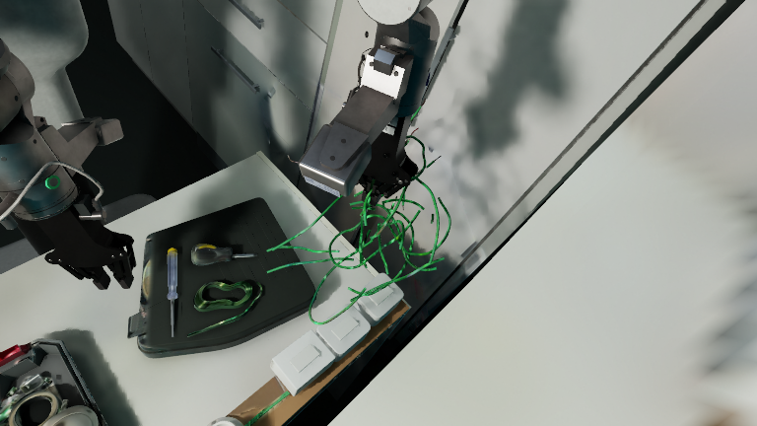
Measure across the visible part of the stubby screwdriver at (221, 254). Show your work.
Physical size ≈ 9.9 cm
Edge pixels: (191, 254), (257, 254)
Apparent size = 257 - 191 = 66 px
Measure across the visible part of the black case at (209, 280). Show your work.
Physical size ≈ 22.1 cm
Edge pixels: (189, 220), (233, 347)
Apparent size = √((233 - 189)² + (347 - 220)²) = 134 px
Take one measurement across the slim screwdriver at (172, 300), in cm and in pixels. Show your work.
Physical size ≈ 13.1 cm
Edge pixels: (172, 251), (172, 337)
Apparent size = 337 - 251 = 86 px
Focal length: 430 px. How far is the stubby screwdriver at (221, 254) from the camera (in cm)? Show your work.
Distance from the camera = focal length · physical size / apparent size = 430 · 9.9 / 66 = 64.5 cm
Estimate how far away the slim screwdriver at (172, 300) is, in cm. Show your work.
Distance from the camera = focal length · physical size / apparent size = 430 · 13.1 / 86 = 65.5 cm
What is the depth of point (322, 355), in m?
0.63
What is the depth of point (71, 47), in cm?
51.6
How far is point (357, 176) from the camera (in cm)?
34.9
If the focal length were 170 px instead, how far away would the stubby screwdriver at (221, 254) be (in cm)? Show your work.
Distance from the camera = focal length · physical size / apparent size = 170 · 9.9 / 66 = 25.5 cm
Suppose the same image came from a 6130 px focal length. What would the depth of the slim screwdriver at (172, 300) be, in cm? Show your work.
Distance from the camera = focal length · physical size / apparent size = 6130 · 13.1 / 86 = 933.8 cm
